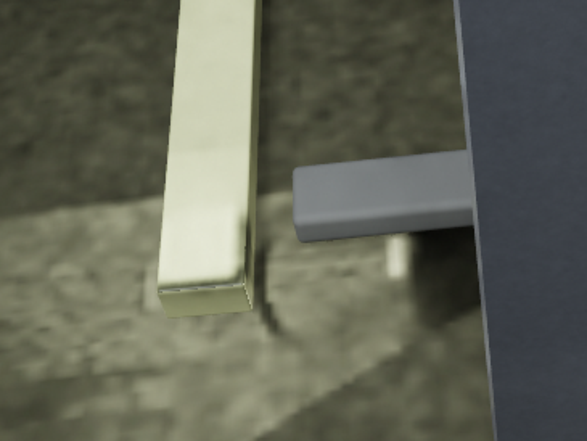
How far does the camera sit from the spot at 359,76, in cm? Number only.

116.4

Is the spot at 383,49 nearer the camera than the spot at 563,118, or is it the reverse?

spot at 563,118

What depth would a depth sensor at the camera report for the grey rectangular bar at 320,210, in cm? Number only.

104.5

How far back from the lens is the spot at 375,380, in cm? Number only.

98.3

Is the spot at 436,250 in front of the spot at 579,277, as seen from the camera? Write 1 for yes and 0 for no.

0

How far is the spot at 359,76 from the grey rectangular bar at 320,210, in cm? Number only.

16.6

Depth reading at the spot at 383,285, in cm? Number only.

103.2

